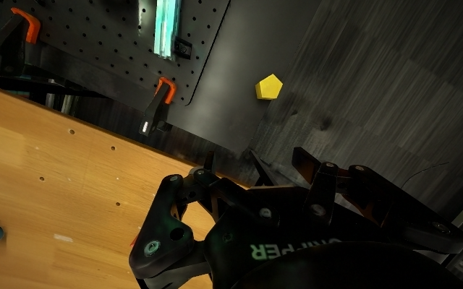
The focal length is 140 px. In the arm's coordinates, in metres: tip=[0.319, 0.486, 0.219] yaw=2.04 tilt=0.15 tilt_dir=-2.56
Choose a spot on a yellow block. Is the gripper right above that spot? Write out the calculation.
Yellow block: pixel (273, 87)
Going straight down, the gripper lands at: (240, 132)
Error right in the image ≈ 0.053 m
Error up in the image ≈ 0.082 m
Image right, in the arm's axes = (cos(yaw), sin(yaw)) = (cos(2.04), sin(2.04)) = (-0.452, 0.892)
Image up, in the arm's axes = (-sin(yaw), cos(yaw)) = (-0.892, -0.452)
Move = error right × image right + error up × image up = 0.053 × (-0.452, 0.892) + 0.082 × (-0.892, -0.452) = (-0.097, 0.010) m
Goal = tip + move = (0.319, 0.486) + (-0.097, 0.010) = (0.222, 0.496) m
Distance to move = √((-0.097)² + 0.010²) = 0.098 m
Lined up (within 0.02 m)? 0.098 ≥ 0.02, so no
